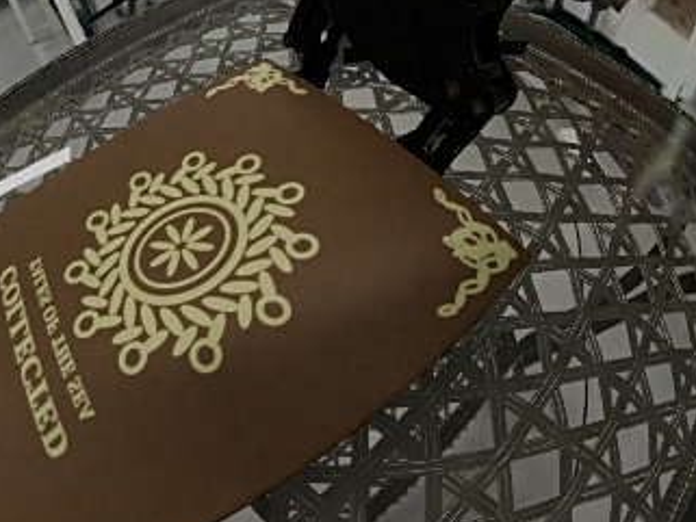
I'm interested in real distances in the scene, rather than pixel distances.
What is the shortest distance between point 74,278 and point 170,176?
5.1 centimetres

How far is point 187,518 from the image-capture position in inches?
2.90

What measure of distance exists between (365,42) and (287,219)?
0.071 m

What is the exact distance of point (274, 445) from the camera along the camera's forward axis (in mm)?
85

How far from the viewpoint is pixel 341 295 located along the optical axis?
0.106 metres

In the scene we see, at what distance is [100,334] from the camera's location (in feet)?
0.312

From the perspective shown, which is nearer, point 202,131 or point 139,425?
point 139,425

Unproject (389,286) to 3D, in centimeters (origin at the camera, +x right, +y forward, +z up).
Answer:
(1.2, 10.8, -0.7)

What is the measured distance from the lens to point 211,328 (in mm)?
99

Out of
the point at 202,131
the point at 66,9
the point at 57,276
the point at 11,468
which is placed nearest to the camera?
the point at 11,468

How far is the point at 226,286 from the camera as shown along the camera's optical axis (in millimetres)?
106

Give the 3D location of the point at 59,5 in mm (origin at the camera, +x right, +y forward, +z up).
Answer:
(-1011, 895, 948)

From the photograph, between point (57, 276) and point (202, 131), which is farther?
point (202, 131)

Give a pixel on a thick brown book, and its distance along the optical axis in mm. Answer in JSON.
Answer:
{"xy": [152, 384], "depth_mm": 90}

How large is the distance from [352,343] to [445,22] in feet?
0.321

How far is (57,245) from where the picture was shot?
0.109 meters

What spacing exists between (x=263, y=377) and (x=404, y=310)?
0.041 metres

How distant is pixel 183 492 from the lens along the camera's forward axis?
77mm
